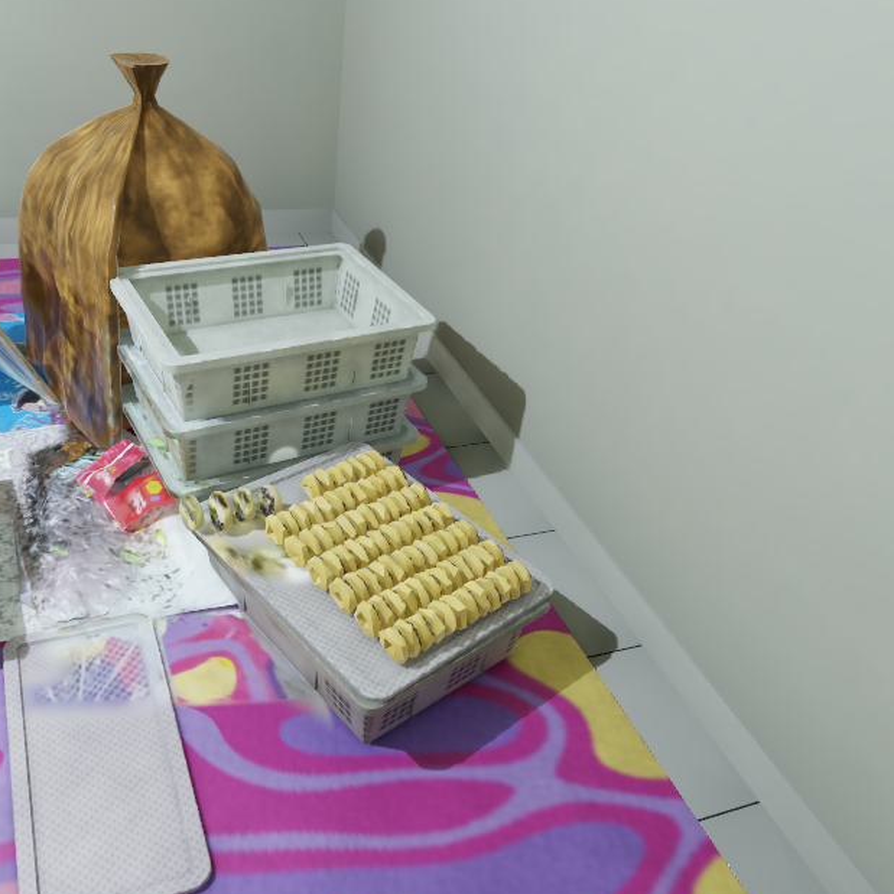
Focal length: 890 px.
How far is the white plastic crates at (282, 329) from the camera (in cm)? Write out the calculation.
Physical size ≈ 67.7 cm
Edge pixels: (136, 346), (430, 312)
Size in the image = √((430 - 136)² + (346 - 312)²) = 296 px
Distance = focal length × physical size / size in the image = 890 × 67.7 / 296 = 203.6 cm
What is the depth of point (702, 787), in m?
1.653
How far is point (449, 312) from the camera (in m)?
2.699
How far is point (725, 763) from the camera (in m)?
1.703
